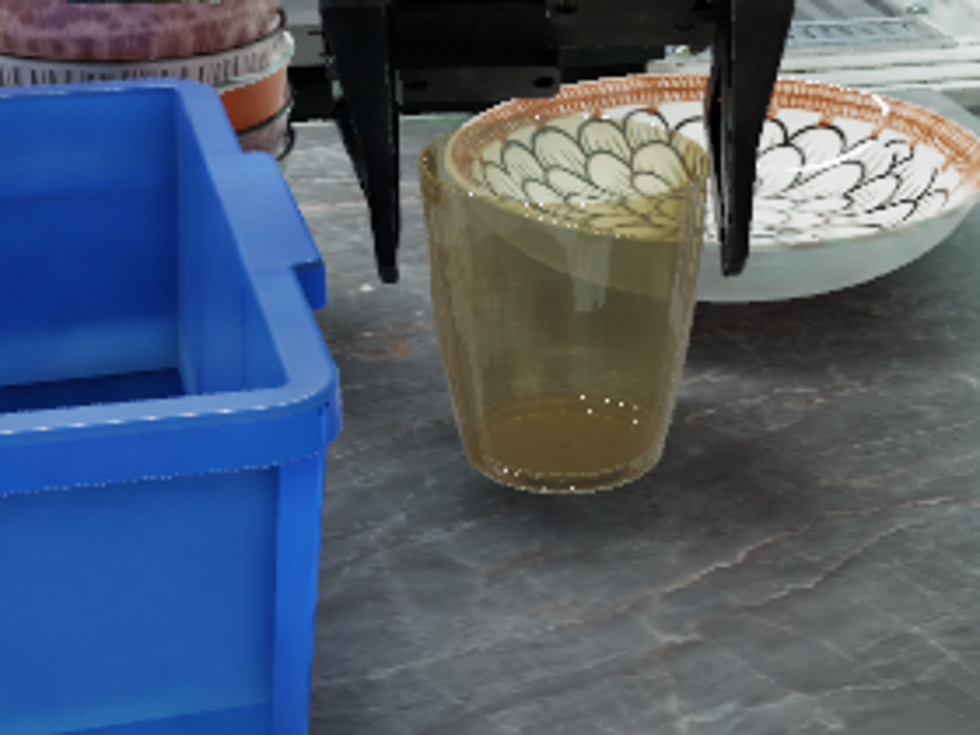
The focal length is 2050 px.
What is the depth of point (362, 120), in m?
0.59
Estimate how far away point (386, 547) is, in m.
0.56
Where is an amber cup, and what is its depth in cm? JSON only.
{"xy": [607, 229], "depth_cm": 54.6}
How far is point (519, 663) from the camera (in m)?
0.50
